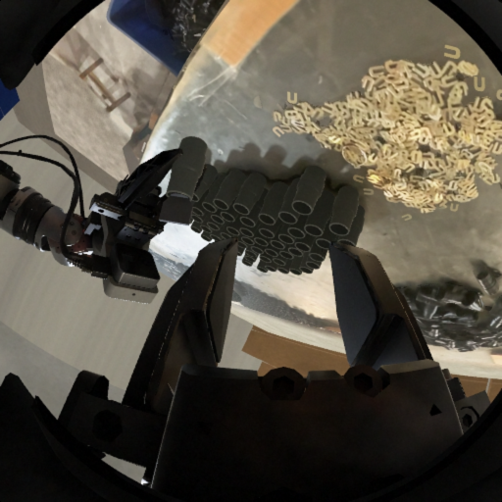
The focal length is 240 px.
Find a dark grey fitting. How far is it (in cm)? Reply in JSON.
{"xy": [226, 199], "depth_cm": 28.2}
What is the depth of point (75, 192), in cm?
23.3
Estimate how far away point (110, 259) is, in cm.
19.2
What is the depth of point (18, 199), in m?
0.188
